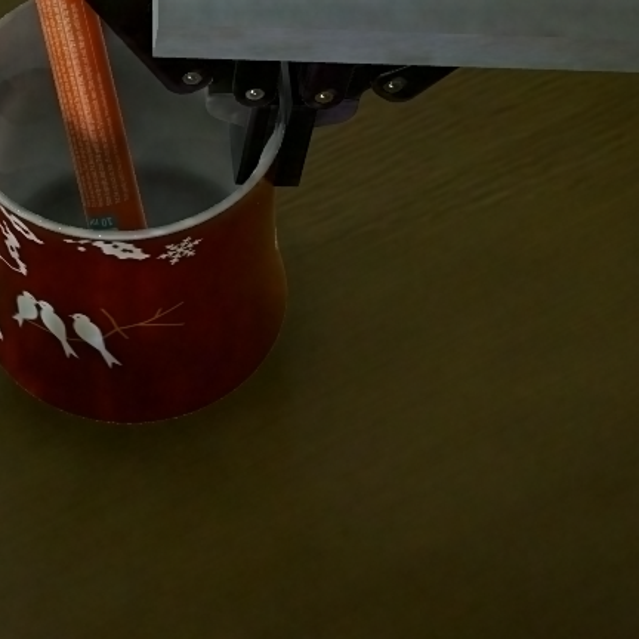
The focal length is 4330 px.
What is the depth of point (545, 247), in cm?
131.5
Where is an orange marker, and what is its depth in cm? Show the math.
Pixel: (104, 130)
Endpoints: (63, 121), (119, 108)
Size in the image = √((119 - 63)² + (121 - 108)²) = 57 px
Real size ≈ 1.6 cm
Depth = focal length × real size / size in the image = 4330 × 1.6 / 57 = 121.5 cm
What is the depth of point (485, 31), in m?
1.025
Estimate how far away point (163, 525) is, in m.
1.264
